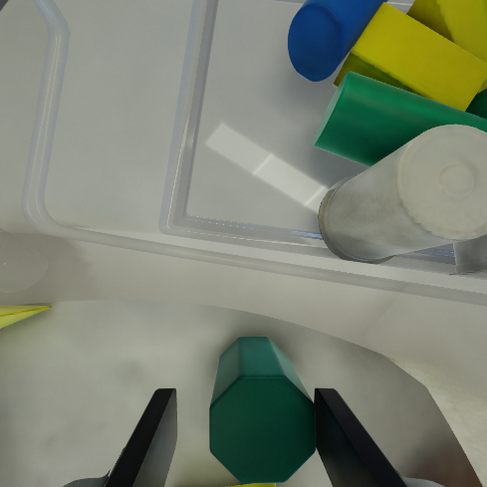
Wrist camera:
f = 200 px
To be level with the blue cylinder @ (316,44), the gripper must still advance 2.7 cm.
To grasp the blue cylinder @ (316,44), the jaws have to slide right.
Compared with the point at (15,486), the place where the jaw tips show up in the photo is higher.
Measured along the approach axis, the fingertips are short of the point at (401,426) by 3.2 cm.
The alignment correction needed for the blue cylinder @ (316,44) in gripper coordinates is 3.4 cm to the right and 15.4 cm up.
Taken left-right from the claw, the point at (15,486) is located 12.9 cm to the left.
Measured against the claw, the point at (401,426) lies right.
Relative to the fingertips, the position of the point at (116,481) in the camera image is lower.
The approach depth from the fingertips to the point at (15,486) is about 3.3 cm.
